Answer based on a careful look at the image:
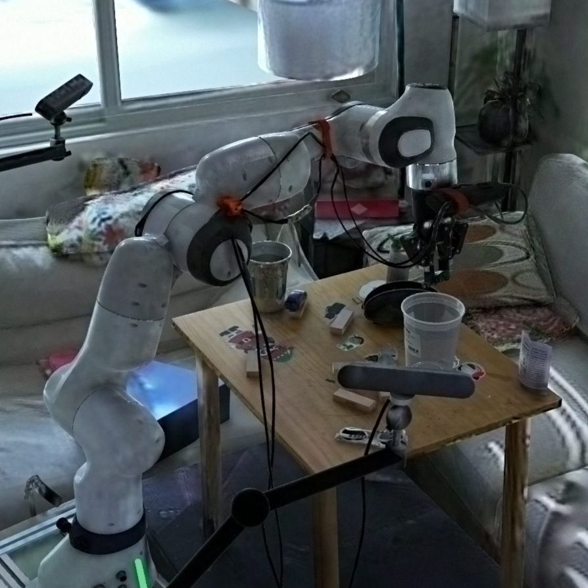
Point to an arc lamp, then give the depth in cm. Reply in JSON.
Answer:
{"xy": [314, 30], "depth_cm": 355.3}

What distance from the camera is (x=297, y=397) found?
2346mm

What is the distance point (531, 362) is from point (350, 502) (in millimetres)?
754

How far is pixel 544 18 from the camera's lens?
154.00 inches

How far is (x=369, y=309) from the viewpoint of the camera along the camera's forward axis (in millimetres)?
2546

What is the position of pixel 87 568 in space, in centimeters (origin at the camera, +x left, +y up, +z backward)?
(33.9, -44.9, -211.6)

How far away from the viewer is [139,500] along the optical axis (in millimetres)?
2123

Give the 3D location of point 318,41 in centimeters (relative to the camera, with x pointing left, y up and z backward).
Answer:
(-6.8, 69.7, -356.7)

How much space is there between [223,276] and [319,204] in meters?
1.963

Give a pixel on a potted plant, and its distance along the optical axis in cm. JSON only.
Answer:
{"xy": [488, 120], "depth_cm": 407.9}

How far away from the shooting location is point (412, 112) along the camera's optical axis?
215.4 centimetres

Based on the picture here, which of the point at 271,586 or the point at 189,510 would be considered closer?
the point at 271,586

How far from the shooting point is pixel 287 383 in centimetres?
238.8

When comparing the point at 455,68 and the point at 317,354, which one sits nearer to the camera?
the point at 317,354

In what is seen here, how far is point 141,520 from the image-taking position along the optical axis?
2141 millimetres

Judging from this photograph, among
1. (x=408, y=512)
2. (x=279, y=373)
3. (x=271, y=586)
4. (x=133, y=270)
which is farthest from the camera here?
(x=408, y=512)

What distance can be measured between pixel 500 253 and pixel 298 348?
4.189 feet

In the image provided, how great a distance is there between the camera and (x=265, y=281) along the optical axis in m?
2.571

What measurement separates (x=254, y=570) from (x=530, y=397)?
0.753 m

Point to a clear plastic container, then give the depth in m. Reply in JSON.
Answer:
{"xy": [441, 322], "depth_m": 2.306}
